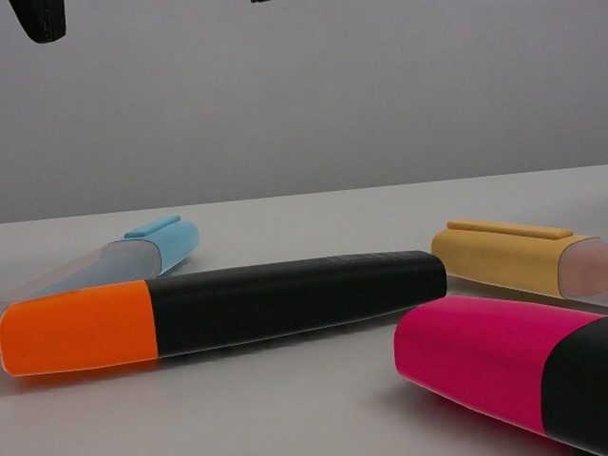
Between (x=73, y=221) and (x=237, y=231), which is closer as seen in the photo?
(x=237, y=231)

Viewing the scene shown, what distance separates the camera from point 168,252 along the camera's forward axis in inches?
9.13

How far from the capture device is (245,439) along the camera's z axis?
0.353ft

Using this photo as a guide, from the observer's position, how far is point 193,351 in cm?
14.6

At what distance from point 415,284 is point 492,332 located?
5.9 cm

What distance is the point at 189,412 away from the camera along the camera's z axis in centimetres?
12.0

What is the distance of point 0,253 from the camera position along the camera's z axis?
1.052 feet

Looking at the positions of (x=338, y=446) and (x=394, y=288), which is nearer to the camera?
(x=338, y=446)

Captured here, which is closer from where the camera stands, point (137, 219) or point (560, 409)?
point (560, 409)

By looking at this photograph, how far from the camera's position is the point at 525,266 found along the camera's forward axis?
0.169 meters

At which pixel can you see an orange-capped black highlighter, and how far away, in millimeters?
(238, 308), 146 millimeters

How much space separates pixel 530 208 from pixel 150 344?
237mm

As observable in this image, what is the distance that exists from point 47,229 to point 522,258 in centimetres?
31.0

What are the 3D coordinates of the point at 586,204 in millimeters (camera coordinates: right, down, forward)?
(138, -11, 322)

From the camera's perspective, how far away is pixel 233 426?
0.370ft

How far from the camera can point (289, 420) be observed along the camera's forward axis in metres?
0.113

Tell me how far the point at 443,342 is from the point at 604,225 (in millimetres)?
188

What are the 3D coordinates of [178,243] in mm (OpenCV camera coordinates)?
(-46, 6, 242)
